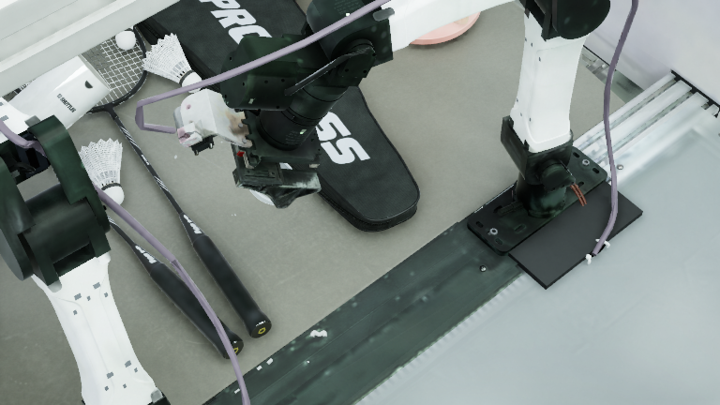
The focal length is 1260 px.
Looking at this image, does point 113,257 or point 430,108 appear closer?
point 113,257

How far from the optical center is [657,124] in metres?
1.74

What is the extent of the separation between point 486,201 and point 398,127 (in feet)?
0.55

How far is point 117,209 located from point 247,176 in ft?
0.58

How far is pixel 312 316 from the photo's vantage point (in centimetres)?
152.9

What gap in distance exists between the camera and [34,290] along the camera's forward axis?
154.0cm

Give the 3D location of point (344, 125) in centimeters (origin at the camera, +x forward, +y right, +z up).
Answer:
(168.9, -2.1, 10.4)

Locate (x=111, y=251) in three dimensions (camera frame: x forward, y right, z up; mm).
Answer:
(1578, -312, -62)

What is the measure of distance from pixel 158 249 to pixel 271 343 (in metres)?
0.31

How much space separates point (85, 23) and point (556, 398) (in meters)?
1.10

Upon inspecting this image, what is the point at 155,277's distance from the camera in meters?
1.53

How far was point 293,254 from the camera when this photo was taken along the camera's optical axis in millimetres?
1584

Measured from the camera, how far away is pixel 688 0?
1700 millimetres

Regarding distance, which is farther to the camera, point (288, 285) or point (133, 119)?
point (133, 119)

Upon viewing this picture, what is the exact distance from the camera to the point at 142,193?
163.6 centimetres

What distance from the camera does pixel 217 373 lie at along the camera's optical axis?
1.48 meters

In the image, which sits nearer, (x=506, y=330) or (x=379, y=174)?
(x=506, y=330)
